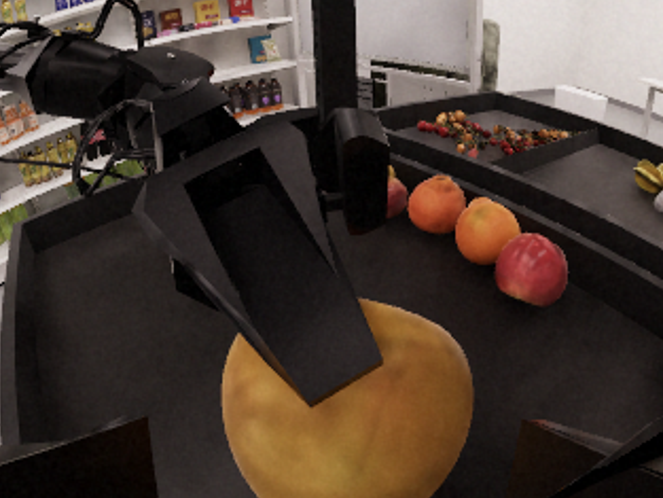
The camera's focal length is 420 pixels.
> From where this photo was taken, how far away is point x=85, y=340?
Around 49.0 cm.
> From where this photo was taken, how far away is the tangelo located at x=448, y=200?
Around 62.2 cm.
> From where this photo was taken, how far away is point x=619, y=357?
Around 42.0 cm.
> From where this photo was taken, how far away is point x=397, y=473?
Around 9.2 cm.
> From where this photo was taken, how far away is point x=212, y=475?
Around 32.8 cm.
